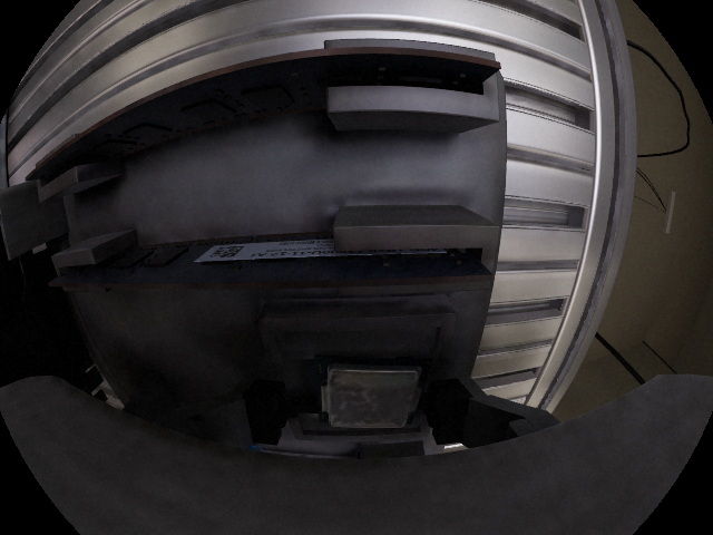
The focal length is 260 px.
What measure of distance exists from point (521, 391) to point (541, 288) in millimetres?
66

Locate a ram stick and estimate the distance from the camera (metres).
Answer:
(136, 133), 0.043 metres

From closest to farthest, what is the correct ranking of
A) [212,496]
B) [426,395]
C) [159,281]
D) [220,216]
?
[212,496] → [159,281] → [220,216] → [426,395]

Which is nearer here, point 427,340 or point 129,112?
point 129,112

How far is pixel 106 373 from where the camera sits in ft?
0.350

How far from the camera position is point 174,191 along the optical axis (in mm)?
67

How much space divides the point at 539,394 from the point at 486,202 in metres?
0.126

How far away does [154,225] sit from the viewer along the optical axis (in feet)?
0.234

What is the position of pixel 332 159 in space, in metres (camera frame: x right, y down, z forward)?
(-0.006, -0.028, 0.065)

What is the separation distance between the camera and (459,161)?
65 millimetres

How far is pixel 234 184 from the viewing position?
2.65 inches

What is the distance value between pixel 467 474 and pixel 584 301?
0.113 meters

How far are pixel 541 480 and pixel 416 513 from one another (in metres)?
0.020

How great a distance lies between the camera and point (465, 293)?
8.0 centimetres

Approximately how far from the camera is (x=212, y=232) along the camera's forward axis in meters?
0.073

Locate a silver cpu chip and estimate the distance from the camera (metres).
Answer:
[345,381], 0.078 metres

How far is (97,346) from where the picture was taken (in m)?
0.097

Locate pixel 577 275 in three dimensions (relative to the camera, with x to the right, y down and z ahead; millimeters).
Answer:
(98, 4, 88)

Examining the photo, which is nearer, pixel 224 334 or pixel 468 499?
pixel 468 499
